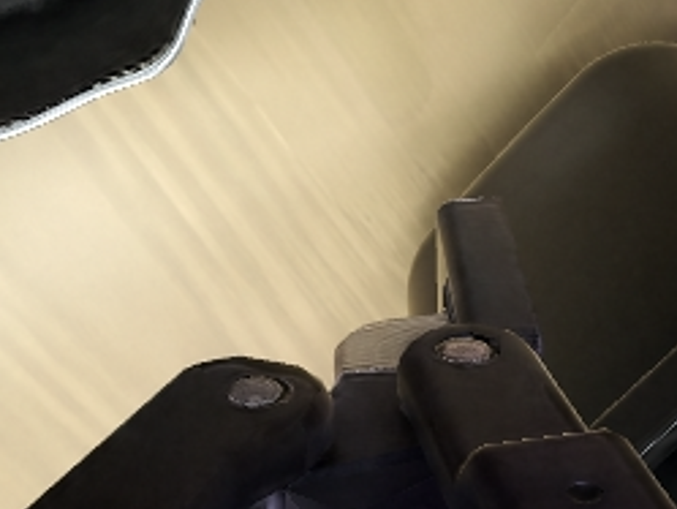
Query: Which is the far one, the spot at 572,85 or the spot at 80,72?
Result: The spot at 572,85.
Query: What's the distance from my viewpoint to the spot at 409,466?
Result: 11.8 cm.
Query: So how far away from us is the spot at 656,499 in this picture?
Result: 9.3 cm.
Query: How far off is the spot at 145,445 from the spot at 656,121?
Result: 22.4 cm.
